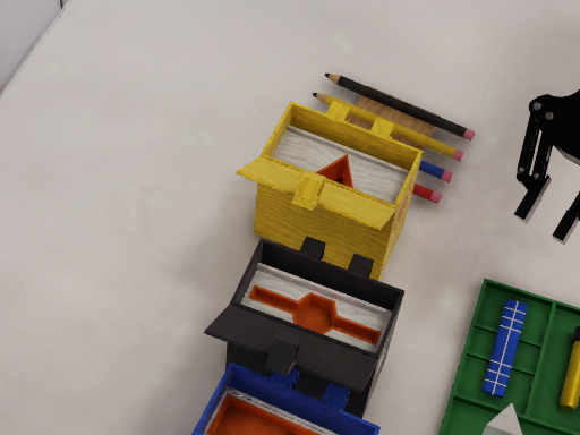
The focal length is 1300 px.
range the blue pencil at (427,169) to the red pencil at (423,192) = 2.3 cm
range the yellow pencil at (356,112) to the blue slab at (502,352) = 22.9 cm
range the yellow box at (310,159) to the black pencil at (368,93) = 14.0 cm
range pixel (223,39) to pixel (266,296) = 29.8 cm
range pixel (378,51) to pixel (145,204) = 24.6 cm
range pixel (297,232) to pixel (28,250) = 19.8 cm
depth of the red pencil at (423,192) = 99.2 cm
